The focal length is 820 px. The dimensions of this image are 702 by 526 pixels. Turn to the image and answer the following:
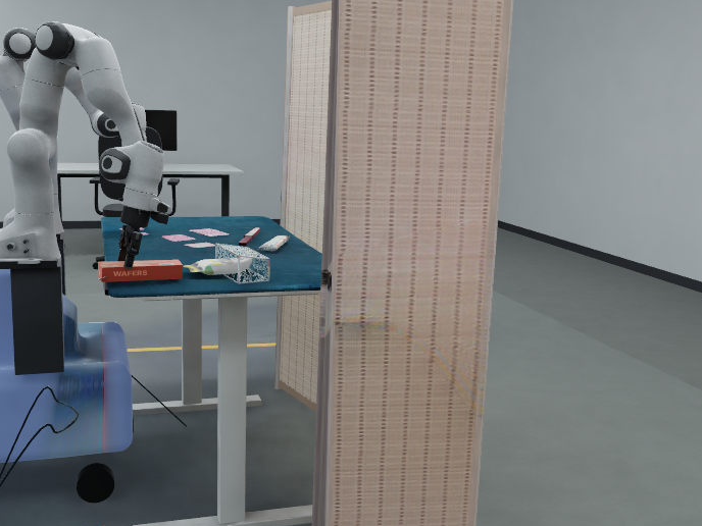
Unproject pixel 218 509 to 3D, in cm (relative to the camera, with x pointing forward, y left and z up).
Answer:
(252.3, 40.9, -76.2)

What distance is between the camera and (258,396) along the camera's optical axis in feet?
11.912

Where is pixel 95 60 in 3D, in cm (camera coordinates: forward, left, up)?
(222.1, 69.9, 55.4)

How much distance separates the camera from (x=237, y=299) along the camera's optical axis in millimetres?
2397

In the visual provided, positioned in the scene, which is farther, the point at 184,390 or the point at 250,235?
the point at 184,390

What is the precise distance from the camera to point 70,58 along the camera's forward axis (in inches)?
89.23

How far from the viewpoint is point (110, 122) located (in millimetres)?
2897

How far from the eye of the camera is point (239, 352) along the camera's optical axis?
7.974ft

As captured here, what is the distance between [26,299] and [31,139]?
1.570ft

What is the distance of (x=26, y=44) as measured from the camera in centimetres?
269.0

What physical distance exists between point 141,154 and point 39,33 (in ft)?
1.491

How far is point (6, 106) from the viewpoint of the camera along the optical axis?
2787mm

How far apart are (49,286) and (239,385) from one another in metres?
0.640

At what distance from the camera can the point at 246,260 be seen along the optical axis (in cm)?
238.3

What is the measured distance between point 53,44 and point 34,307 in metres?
0.772

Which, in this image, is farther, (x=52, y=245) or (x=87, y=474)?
(x=87, y=474)

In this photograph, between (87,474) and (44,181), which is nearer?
(44,181)
